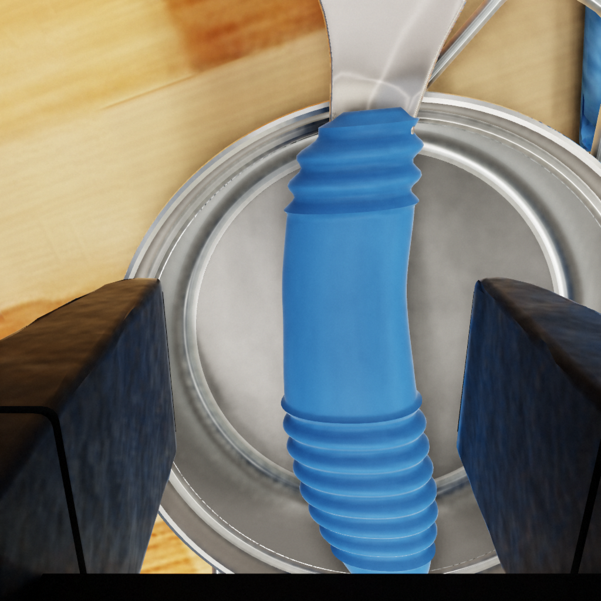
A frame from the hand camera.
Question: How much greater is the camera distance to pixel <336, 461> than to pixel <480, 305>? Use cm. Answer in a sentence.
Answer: Pixel <336, 461> is more remote from the camera than pixel <480, 305> by 2.9 centimetres.

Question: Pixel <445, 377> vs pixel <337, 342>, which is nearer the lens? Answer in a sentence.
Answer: Of the two, pixel <445, 377> and pixel <337, 342>, the one nearest the camera is pixel <337, 342>.

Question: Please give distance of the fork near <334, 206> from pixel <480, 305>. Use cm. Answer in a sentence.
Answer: Taking depth into account, the fork near <334, 206> and pixel <480, 305> are 2.7 centimetres apart.

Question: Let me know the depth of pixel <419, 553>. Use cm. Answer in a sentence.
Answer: Pixel <419, 553> has a depth from the camera of 10.7 centimetres.

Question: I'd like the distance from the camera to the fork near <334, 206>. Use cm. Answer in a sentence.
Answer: The distance between the camera and the fork near <334, 206> comes out to 8.6 centimetres.

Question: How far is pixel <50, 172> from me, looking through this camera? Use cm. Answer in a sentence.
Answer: The range from the camera to pixel <50, 172> is 12.3 centimetres.

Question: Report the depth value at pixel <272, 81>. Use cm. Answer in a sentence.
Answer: Relative to the camera, pixel <272, 81> sits at a depth of 11.7 centimetres.

